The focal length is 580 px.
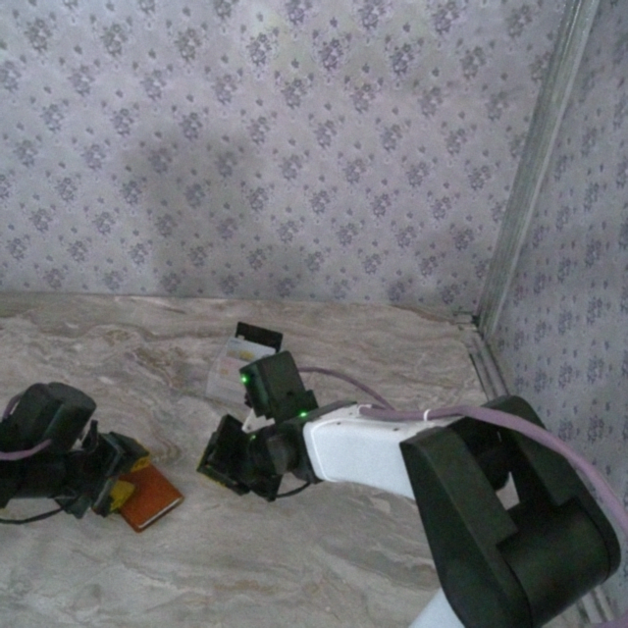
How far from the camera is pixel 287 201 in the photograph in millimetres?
1087

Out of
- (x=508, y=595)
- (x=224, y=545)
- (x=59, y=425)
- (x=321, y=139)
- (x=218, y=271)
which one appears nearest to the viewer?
(x=508, y=595)

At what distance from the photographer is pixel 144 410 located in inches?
37.03

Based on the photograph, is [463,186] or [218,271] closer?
[463,186]

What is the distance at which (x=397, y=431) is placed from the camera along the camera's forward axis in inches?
16.14

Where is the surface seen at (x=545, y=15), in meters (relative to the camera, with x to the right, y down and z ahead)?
(0.362, -0.468, 0.915)

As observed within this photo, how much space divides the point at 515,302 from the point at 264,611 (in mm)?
735

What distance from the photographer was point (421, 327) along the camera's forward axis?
3.852 feet

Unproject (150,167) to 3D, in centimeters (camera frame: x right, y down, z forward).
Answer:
(-29.1, -26.1, 103.9)

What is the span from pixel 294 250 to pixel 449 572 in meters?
0.85

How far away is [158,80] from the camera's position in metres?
0.95

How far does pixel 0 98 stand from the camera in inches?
37.85

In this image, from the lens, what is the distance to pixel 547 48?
3.097 feet

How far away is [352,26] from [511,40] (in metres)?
0.26

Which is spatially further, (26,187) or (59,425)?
(26,187)

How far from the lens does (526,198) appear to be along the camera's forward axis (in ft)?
3.42

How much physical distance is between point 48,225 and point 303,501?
706 millimetres

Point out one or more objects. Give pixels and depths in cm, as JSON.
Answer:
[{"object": "clear plastic card rack", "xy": [229, 392], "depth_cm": 95.7}]
